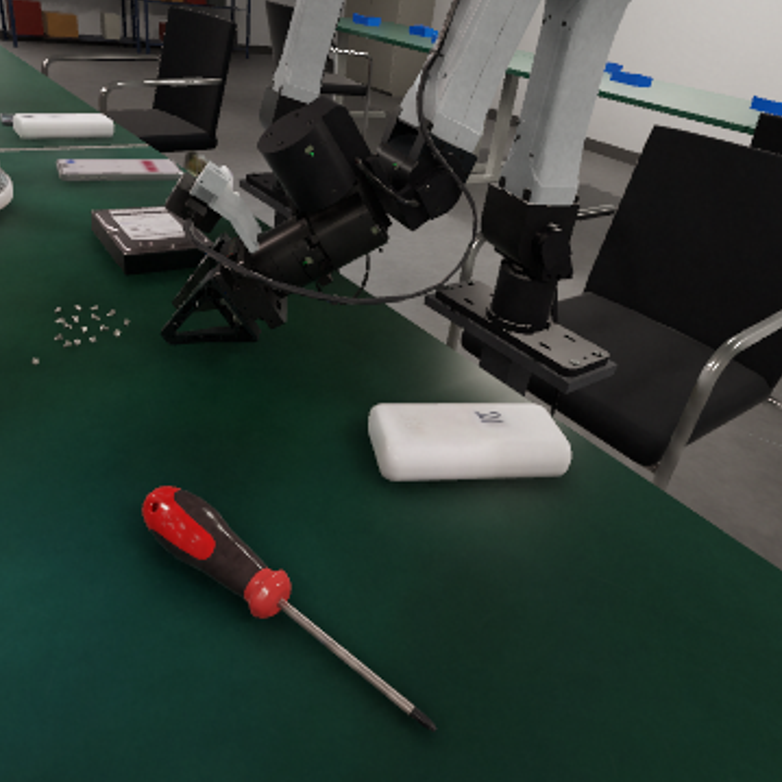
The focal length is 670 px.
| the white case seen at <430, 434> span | 14.9 cm |
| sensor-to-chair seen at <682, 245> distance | 144.6 cm |
